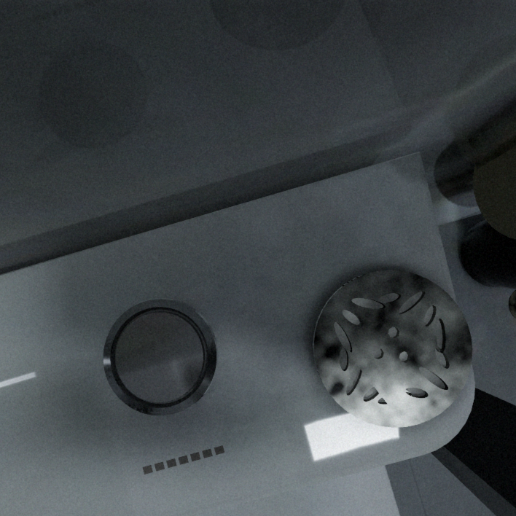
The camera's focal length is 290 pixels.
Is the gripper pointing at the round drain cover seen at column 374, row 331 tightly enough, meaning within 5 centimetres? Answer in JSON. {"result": false}
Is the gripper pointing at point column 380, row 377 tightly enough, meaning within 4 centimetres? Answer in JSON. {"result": false}
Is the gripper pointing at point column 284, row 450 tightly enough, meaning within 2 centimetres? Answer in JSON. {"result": false}
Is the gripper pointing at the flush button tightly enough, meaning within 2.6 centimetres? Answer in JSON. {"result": false}
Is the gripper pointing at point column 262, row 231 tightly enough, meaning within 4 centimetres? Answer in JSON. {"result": false}
